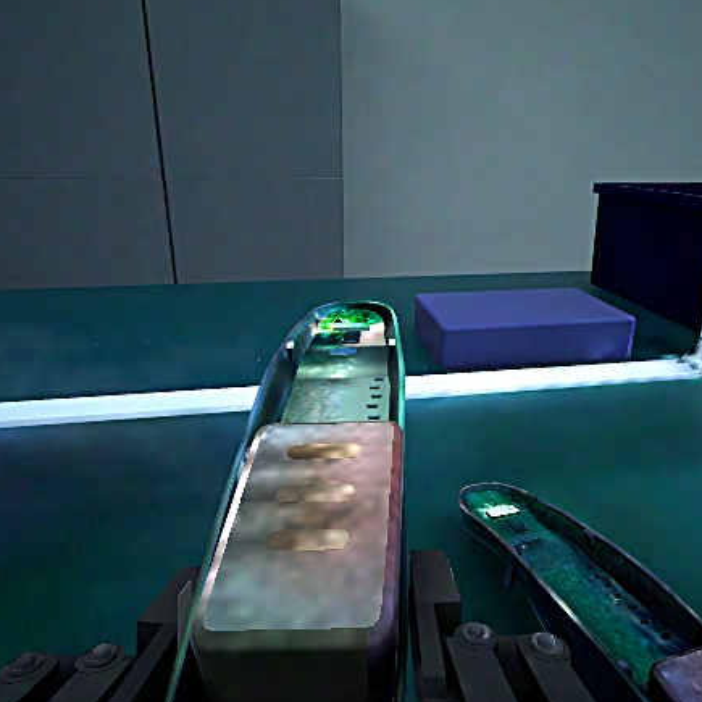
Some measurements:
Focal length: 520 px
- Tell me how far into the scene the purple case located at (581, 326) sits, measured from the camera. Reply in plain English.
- Measured from the camera, the purple case located at (581, 326) is 48.0cm away.
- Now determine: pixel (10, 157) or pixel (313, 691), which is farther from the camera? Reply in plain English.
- Of pixel (10, 157) and pixel (313, 691), the one farther from the camera is pixel (10, 157).
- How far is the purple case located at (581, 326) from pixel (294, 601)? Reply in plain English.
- The distance separating the purple case located at (581, 326) and pixel (294, 601) is roughly 46.2cm.
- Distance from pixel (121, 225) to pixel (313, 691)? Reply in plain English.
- A string stretched from pixel (313, 691) to pixel (121, 225) would measure 105.9cm.
